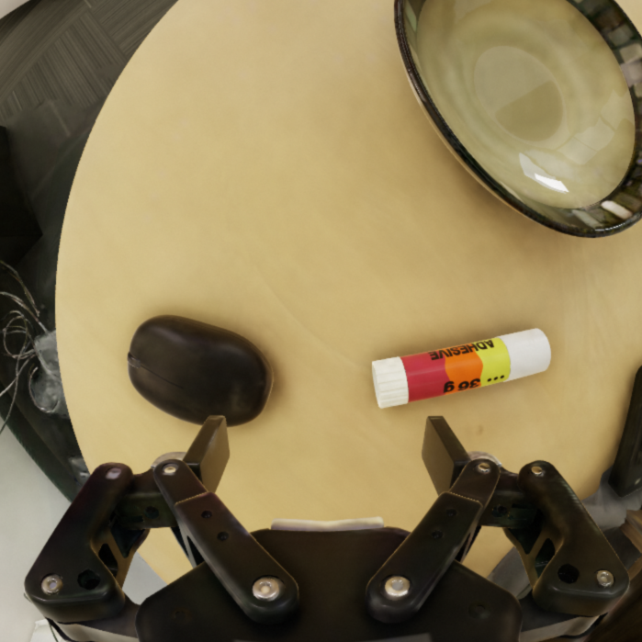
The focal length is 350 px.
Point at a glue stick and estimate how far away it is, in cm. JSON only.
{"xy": [403, 375], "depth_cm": 19.1}
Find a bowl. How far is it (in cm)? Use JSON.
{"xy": [602, 140], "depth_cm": 16.5}
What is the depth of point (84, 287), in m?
0.206
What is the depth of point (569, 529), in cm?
6.2
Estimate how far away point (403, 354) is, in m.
0.216
